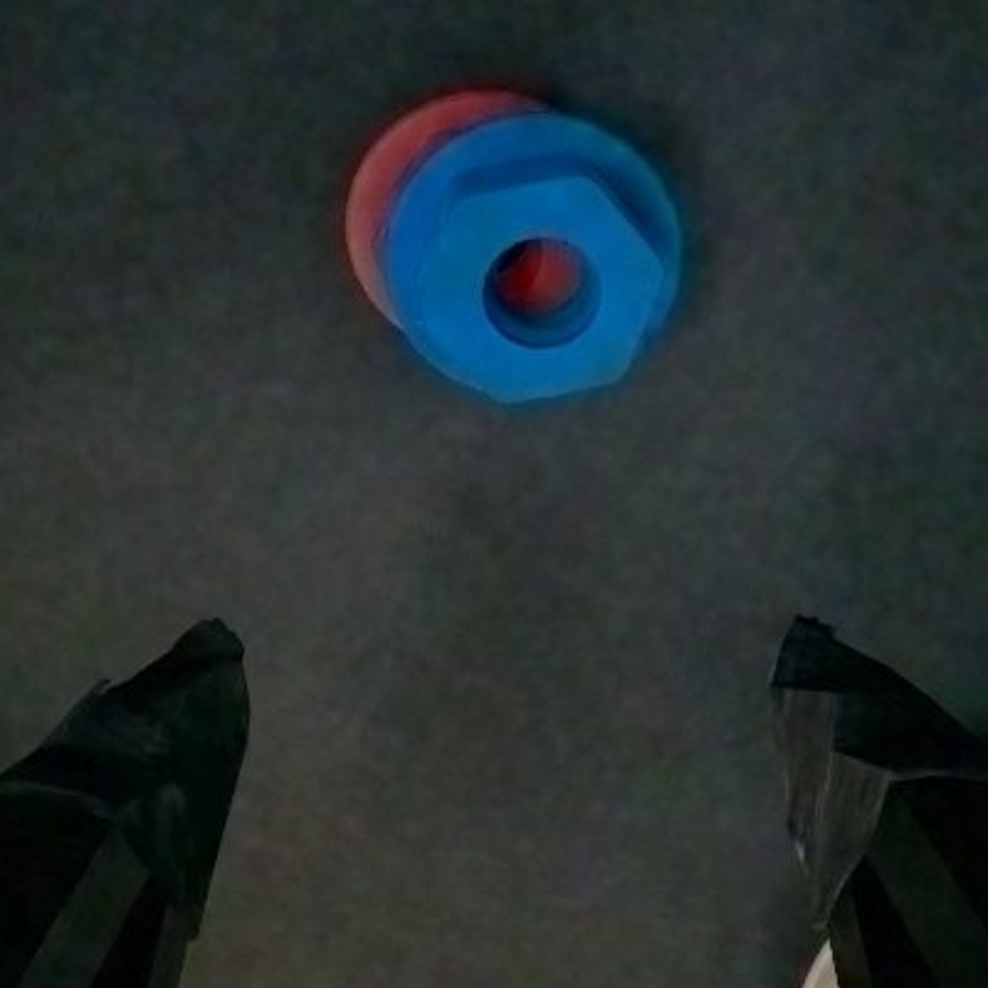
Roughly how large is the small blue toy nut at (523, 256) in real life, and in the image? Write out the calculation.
True size: about 3.4 cm
Edges: (383, 256), (681, 256)
Size in the image = 681 - 383 = 298 px
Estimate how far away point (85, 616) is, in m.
0.186
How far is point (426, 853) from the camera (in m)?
0.216
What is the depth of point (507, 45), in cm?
14.3
